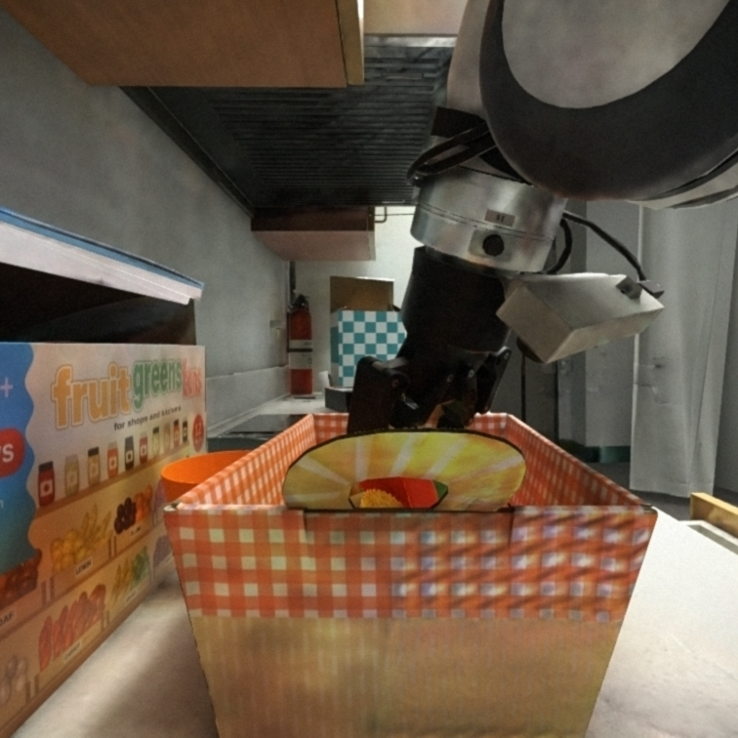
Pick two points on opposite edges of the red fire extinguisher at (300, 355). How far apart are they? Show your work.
Physical size ≈ 37.0 cm
Endpoints: (300, 292), (300, 394)
Size in the image = 394 - 292 = 102 px
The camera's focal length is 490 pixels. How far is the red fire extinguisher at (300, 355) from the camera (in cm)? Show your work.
Depth = focal length × physical size / size in the image = 490 × 37.0 / 102 = 177.7 cm
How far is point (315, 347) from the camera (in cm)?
192.3
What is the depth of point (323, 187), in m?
1.223
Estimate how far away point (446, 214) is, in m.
0.275
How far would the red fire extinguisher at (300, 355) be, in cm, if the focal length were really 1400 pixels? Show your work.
Depth = focal length × physical size / size in the image = 1400 × 37.0 / 102 = 507.8 cm
